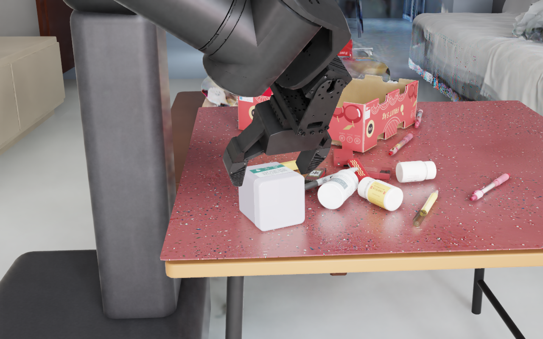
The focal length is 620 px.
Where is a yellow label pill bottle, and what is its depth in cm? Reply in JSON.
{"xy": [389, 201], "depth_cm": 90.6}
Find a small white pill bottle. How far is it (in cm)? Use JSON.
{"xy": [415, 169], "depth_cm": 101.0}
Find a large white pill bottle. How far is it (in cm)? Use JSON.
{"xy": [340, 193], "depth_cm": 91.0}
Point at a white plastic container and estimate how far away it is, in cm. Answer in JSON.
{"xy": [247, 202], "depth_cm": 87.9}
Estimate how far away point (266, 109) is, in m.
0.776
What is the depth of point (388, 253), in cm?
80.7
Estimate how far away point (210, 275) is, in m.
0.791
